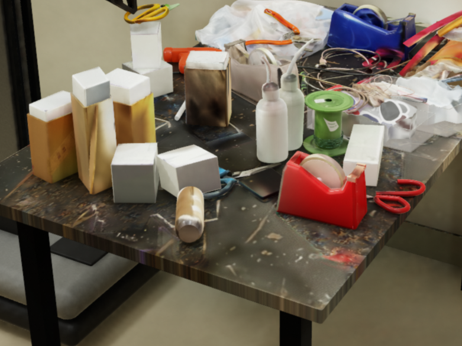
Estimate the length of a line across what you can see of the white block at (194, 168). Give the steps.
Physical size ~ 11.3 cm
Edges: (159, 175), (218, 165)
Size in the image = sqrt((218 - 159)**2 + (175 - 165)**2) = 60 px
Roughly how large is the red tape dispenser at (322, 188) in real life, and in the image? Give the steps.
Physical size ~ 15.2 cm
Edges: (281, 179), (366, 198)
Size in the image = sqrt((366 - 281)**2 + (198 - 179)**2) = 87 px
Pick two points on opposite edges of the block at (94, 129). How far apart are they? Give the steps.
Physical size ~ 22.4 cm
Edges: (88, 69), (101, 191)
Size in the image = sqrt((101 - 88)**2 + (191 - 69)**2) = 123 px
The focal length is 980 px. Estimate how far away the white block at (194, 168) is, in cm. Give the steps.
Depth = focal length * physical size / size in the image = 980 * 11.3 / 60 = 184.6 cm
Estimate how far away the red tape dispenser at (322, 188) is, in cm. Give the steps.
Depth = focal length * physical size / size in the image = 980 * 15.2 / 87 = 171.2 cm
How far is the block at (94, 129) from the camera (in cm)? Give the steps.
Depth = focal length * physical size / size in the image = 980 * 22.4 / 123 = 178.5 cm
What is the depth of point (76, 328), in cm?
241.6
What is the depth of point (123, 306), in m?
2.650
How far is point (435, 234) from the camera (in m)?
2.820
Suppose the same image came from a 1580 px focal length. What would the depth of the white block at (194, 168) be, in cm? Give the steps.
Depth = focal length * physical size / size in the image = 1580 * 11.3 / 60 = 297.6 cm
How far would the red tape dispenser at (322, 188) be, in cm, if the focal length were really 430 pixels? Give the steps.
Depth = focal length * physical size / size in the image = 430 * 15.2 / 87 = 75.1 cm
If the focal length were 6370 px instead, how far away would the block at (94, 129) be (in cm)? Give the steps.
Depth = focal length * physical size / size in the image = 6370 * 22.4 / 123 = 1160.1 cm
